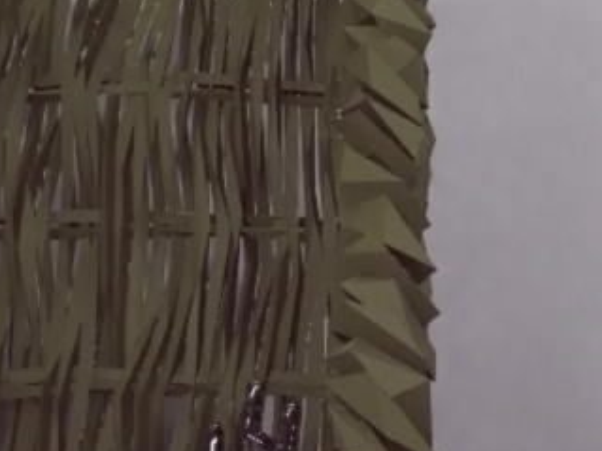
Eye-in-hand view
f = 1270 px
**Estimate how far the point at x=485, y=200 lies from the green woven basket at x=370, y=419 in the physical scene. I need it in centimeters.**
about 20.4 cm

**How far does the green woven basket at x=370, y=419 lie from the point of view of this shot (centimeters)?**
about 7.9 cm

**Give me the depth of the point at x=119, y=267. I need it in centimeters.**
about 20.6 cm

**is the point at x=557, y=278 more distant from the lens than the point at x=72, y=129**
yes

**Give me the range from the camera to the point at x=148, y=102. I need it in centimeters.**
about 21.9 cm

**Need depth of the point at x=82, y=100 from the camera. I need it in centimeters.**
about 22.0 cm

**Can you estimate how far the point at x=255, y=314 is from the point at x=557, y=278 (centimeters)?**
about 9.1 cm

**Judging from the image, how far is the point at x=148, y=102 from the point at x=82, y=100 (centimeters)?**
about 1.2 cm

